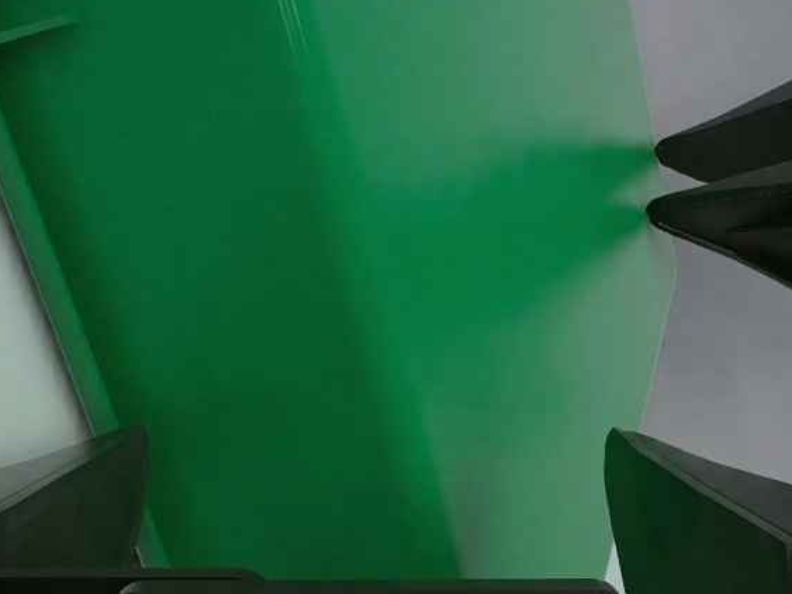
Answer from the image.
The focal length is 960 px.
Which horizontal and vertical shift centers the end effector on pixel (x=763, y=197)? Right 6.4 in / up 2.9 in.
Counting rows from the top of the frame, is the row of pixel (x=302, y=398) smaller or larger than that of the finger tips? Smaller.
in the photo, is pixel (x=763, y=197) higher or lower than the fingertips Higher.
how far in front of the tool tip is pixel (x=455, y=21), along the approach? 1.4 in.
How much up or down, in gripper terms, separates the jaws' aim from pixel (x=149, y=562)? Down 0.5 in.
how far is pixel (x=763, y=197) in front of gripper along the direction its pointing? 8.7 in.
